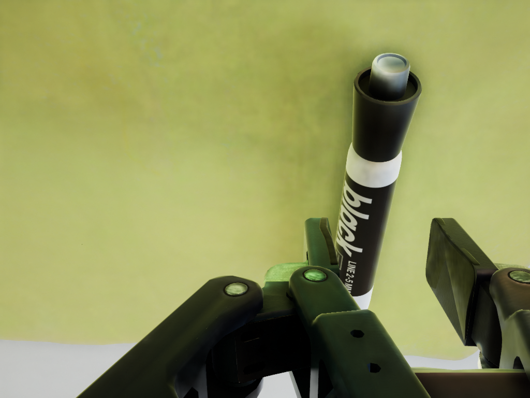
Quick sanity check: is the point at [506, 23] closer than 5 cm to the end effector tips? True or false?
false
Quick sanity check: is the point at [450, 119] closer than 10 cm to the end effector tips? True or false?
true
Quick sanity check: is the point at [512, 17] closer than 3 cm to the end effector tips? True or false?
false
